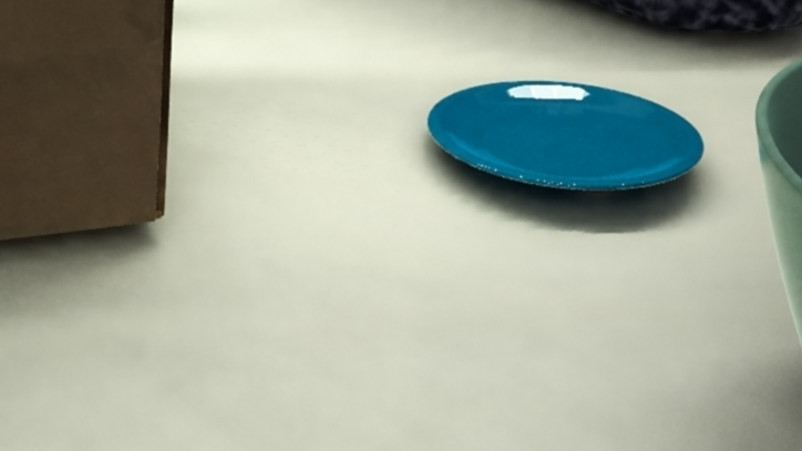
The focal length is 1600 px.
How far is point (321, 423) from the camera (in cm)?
44.3
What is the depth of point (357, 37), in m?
0.687
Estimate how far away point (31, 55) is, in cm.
48.1
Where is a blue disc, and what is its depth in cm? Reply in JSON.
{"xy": [571, 137], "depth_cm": 59.7}
